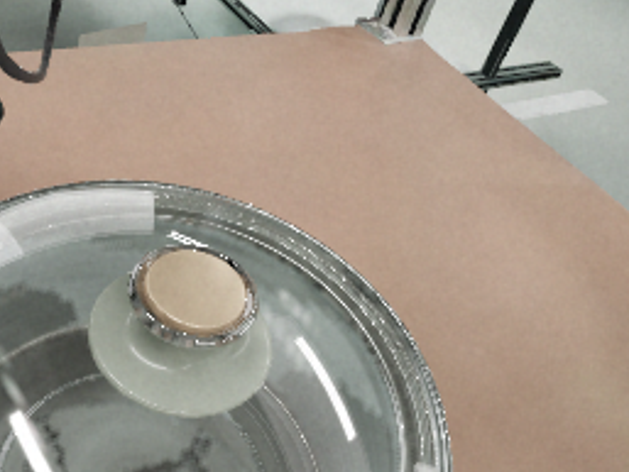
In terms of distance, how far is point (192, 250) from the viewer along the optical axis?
0.277 m

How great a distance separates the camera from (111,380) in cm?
25.7

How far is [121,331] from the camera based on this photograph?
0.270 metres

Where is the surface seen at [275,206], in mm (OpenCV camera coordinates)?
(-34, -25, 630)

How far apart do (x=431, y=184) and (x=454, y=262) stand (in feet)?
0.350

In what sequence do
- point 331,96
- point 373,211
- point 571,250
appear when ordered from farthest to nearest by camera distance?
point 331,96 > point 571,250 > point 373,211

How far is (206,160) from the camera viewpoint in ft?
2.134

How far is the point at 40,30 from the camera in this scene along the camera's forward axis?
2138mm

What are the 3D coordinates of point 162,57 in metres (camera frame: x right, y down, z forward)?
(-0.158, -0.186, 0.759)

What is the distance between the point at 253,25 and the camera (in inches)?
84.55

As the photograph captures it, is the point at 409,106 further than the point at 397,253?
Yes

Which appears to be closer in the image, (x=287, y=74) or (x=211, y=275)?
(x=211, y=275)

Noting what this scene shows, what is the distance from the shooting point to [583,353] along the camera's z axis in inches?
23.98

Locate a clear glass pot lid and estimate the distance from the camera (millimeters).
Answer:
(89, 387), 256 millimeters

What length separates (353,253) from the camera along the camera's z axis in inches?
24.24

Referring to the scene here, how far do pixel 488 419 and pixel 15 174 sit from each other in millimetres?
390

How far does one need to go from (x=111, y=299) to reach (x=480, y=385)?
1.119 ft

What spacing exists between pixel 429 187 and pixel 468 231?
0.201ft
